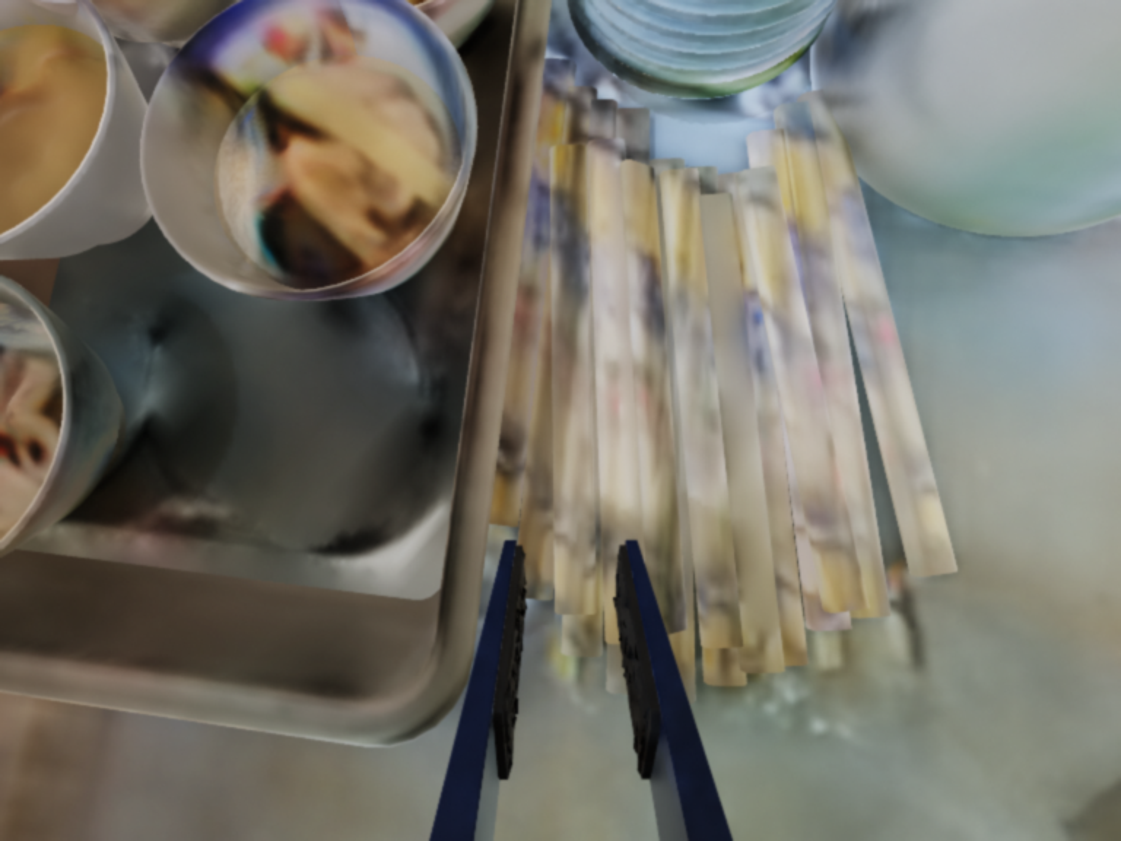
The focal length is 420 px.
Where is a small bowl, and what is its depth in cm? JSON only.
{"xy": [270, 108], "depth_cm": 16.9}
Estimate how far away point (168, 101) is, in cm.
16.0
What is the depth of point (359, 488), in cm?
19.8
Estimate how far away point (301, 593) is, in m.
0.192
